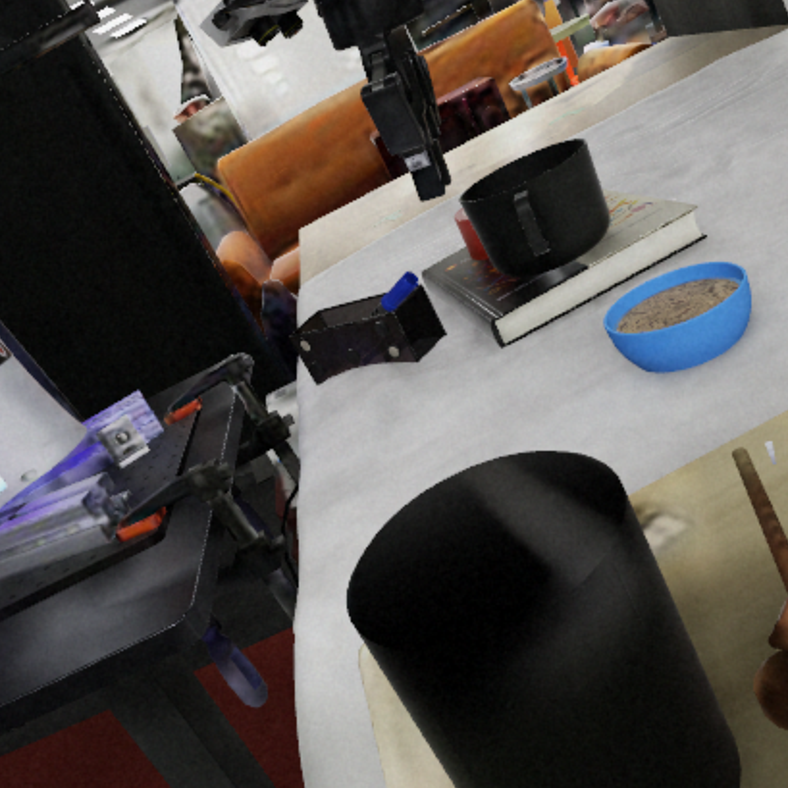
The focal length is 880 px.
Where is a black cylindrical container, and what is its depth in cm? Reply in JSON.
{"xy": [575, 740], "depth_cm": 20.3}
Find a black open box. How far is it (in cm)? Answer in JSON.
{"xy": [320, 343], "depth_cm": 90.1}
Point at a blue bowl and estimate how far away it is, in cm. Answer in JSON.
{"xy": [698, 322], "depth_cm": 56.4}
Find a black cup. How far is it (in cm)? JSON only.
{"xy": [569, 214], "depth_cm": 78.1}
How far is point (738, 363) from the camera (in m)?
0.568
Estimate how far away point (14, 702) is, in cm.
59.2
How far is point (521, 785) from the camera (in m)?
0.211
